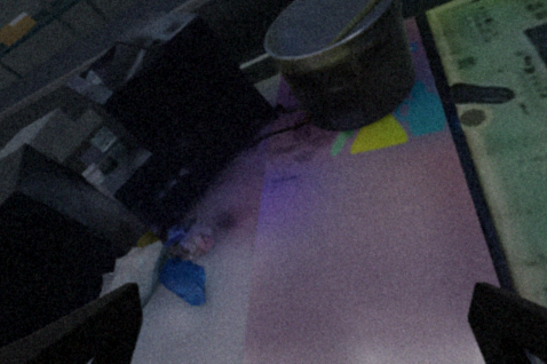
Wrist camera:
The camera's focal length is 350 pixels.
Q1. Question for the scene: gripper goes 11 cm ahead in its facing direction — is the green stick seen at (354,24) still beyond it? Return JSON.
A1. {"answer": true}

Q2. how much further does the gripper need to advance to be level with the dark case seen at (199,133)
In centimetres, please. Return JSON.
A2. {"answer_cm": 28.3}

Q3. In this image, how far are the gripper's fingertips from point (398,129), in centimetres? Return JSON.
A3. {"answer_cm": 25.0}

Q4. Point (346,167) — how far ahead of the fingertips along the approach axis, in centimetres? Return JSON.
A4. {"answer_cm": 22.0}

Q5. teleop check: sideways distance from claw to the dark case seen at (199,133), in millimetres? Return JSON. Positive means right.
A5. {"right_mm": -93}

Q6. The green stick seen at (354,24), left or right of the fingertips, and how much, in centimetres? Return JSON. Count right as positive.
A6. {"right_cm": 6.4}

